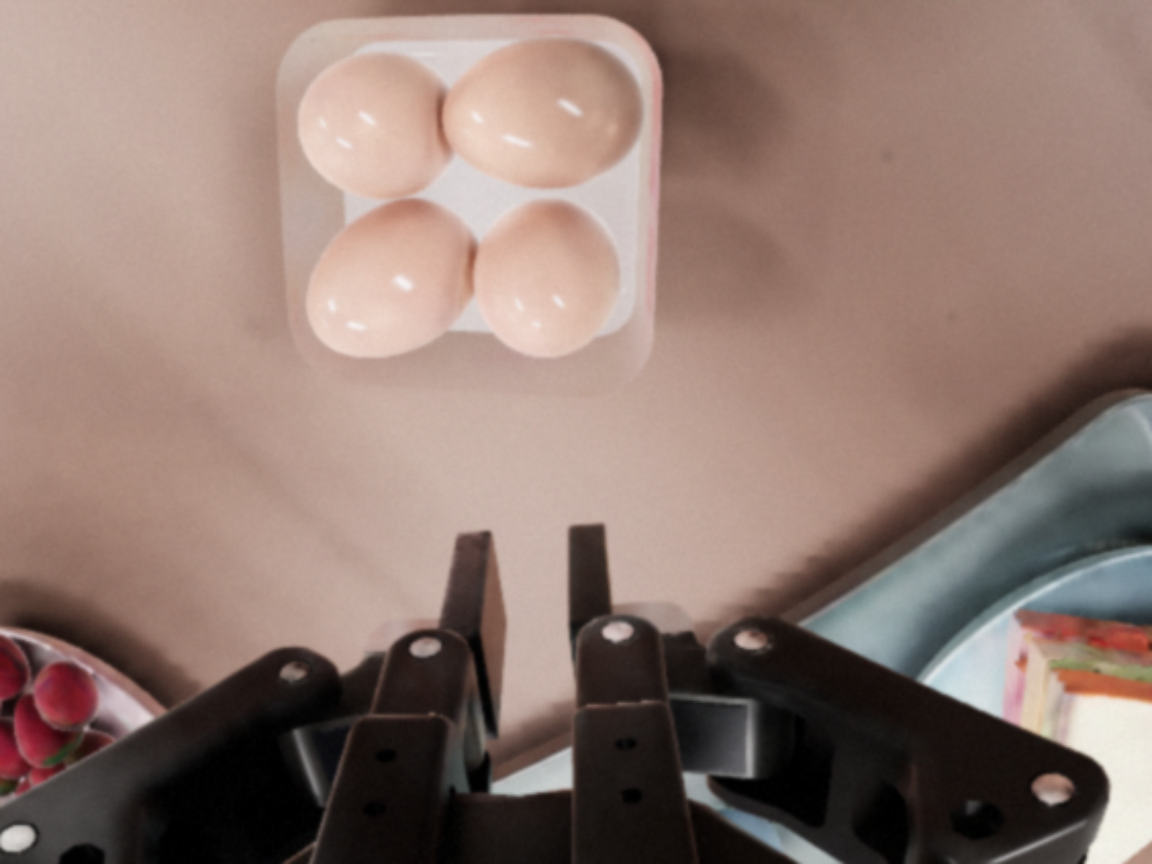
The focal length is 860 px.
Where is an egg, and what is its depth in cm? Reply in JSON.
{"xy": [570, 82], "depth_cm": 19.7}
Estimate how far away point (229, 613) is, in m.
0.311
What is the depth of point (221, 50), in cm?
24.9
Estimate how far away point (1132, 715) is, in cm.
21.4
